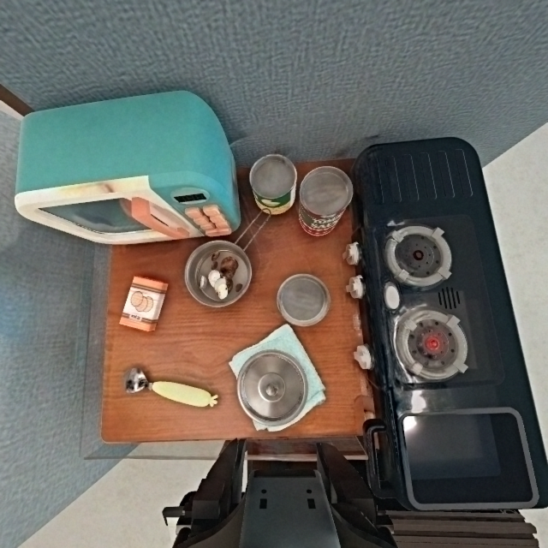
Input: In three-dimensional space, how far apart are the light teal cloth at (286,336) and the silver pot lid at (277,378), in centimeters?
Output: Best guess: 5.8 cm.
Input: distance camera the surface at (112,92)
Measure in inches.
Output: Its depth is about 9.5 in.
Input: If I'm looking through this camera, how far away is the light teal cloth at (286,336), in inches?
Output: Looks like 12.7 in.
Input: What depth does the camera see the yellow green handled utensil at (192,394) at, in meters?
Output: Roughly 0.305 m.
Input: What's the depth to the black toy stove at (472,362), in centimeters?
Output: Depth: 27.3 cm.
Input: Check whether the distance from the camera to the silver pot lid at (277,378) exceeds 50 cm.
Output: No
